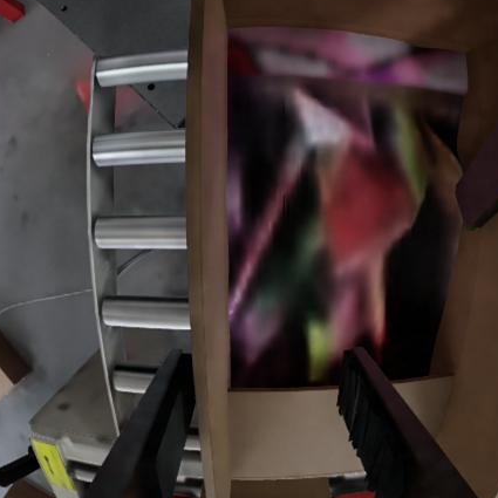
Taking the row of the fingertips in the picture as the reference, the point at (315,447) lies below it.
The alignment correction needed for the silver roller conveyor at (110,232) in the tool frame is 11.3 centimetres to the left and 2.6 centimetres up.
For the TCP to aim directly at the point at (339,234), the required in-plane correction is 2.8 centimetres to the right and 4.1 centimetres up.
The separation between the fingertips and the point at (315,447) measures 6.1 centimetres.
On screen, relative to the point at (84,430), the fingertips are higher.
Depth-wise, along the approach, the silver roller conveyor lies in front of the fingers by 15.4 centimetres.
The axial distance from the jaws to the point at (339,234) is 3.3 centimetres.
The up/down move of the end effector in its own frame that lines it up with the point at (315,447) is 5.2 centimetres down.
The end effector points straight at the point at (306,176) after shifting 1.6 centimetres to the right and 6.3 centimetres up.
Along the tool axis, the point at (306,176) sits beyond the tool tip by 4.0 centimetres.
